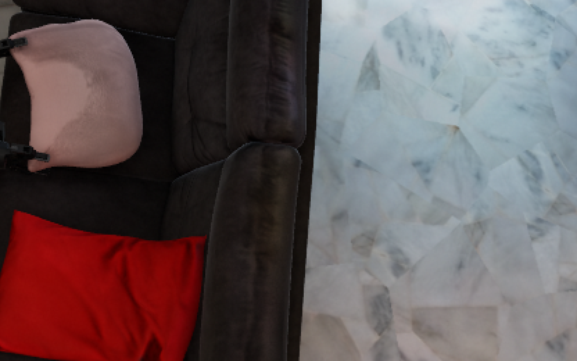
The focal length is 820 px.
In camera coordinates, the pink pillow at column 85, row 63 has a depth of 2.31 m.
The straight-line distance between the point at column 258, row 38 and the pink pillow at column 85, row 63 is 0.51 m.
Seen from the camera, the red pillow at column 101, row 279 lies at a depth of 2.23 m.
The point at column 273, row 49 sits 2.13 m from the camera.
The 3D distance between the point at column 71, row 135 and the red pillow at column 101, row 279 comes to 0.40 m.
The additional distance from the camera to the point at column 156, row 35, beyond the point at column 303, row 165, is 0.47 m.
